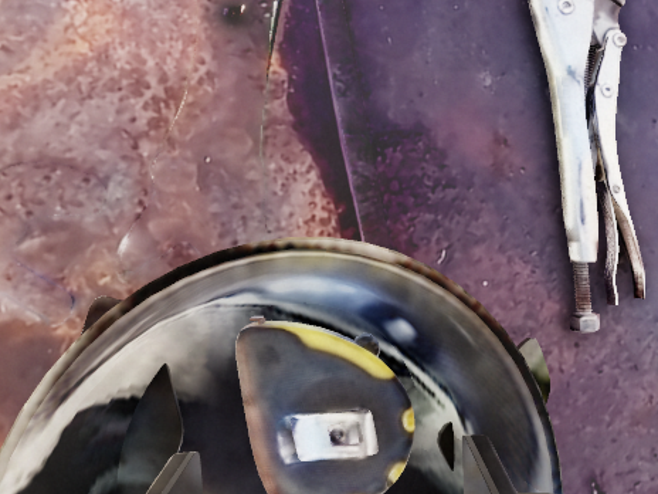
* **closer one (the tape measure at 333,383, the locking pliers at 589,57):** the tape measure
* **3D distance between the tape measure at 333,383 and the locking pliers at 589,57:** 0.233 metres
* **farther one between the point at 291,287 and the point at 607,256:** the point at 607,256
